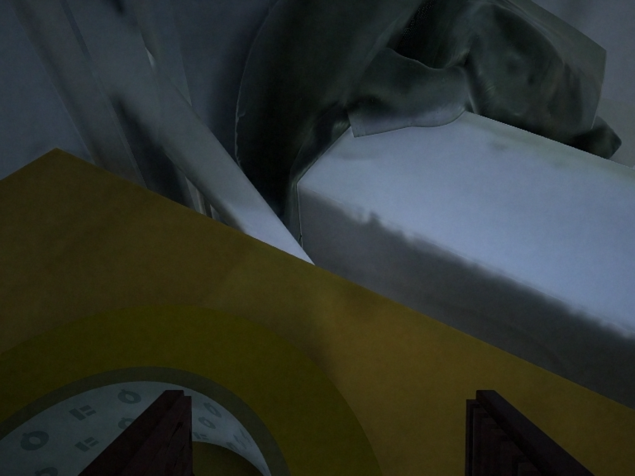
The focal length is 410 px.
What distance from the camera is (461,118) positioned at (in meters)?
0.375

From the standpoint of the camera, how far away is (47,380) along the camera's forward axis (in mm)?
105

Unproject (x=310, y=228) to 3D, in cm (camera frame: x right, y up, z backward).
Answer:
(-0.6, 0.8, -34.7)

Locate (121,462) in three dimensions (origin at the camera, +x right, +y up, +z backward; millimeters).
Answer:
(-29, -33, -61)

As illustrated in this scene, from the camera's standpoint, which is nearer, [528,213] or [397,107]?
[528,213]

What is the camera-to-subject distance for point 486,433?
7.5 cm

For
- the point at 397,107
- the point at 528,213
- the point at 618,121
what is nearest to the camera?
the point at 528,213

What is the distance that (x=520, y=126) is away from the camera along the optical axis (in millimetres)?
494

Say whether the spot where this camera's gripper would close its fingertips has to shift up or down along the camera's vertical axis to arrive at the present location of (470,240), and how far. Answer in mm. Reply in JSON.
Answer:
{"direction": "up", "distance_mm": 42}

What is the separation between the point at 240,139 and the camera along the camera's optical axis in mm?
340

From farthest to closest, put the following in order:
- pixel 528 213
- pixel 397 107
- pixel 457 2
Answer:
pixel 457 2 → pixel 397 107 → pixel 528 213

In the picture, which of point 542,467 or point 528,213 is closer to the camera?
point 542,467

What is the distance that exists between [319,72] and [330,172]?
0.244 ft

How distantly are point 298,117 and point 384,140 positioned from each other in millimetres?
95

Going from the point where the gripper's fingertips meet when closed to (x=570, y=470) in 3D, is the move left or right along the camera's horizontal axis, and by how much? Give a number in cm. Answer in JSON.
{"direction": "right", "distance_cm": 3.4}

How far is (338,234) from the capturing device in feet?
1.082

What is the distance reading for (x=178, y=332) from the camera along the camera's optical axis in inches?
4.49

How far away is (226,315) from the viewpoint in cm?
11.8

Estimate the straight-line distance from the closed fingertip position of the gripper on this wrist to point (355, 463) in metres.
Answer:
0.011

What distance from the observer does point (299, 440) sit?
95 millimetres

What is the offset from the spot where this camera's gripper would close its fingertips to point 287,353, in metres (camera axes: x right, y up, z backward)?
(-0.011, 0.012, -0.023)

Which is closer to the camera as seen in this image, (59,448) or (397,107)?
(59,448)

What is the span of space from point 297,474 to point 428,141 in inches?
12.21

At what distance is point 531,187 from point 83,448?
1.045 ft

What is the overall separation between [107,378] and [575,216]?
0.309 meters

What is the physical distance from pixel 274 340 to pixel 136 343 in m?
0.037

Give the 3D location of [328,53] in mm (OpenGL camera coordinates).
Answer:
(8, 129, -286)
